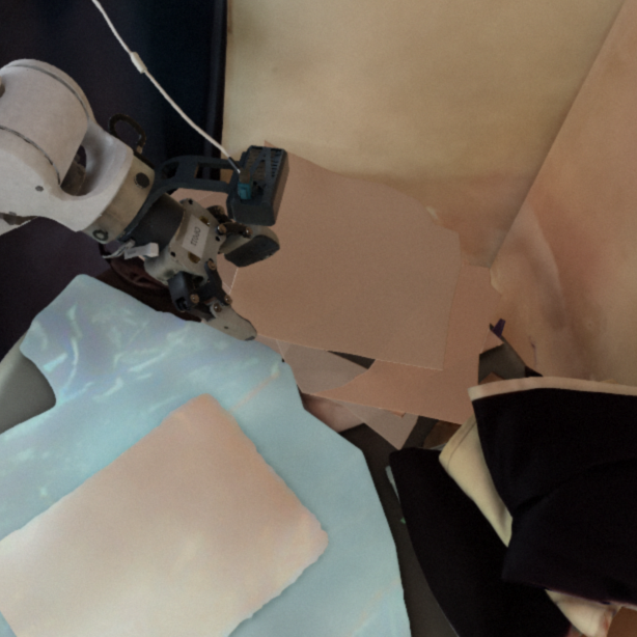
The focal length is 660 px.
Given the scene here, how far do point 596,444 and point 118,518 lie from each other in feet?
1.584

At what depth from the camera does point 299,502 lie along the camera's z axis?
71.5 cm

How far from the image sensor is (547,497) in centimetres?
60.1

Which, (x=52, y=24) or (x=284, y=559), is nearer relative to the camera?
(x=284, y=559)

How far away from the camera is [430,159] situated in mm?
1013

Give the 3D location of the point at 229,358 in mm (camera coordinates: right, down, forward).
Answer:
(-108, 49, 800)

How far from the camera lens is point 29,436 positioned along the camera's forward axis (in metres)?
0.729

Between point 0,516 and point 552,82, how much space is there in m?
0.869

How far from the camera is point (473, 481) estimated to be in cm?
65.0

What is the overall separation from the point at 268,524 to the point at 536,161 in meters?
0.693

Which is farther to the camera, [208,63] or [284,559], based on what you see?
[208,63]

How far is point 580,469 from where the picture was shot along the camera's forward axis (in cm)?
60.6

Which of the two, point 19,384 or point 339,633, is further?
point 19,384

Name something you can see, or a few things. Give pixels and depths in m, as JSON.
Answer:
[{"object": "pinkish-brown sheet", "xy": [327, 413], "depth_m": 0.783}, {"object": "light blue garment", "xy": [111, 368], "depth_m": 0.786}, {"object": "folded garment", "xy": [482, 402], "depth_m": 0.673}, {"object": "creased paper sheet", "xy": [123, 569], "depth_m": 0.659}]

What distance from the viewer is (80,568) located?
65.6cm

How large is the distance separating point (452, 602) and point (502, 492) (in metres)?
0.111

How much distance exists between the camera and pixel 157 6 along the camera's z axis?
28.69 inches

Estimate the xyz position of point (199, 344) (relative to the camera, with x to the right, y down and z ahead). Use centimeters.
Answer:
(-14.5, 3.2, 80.5)
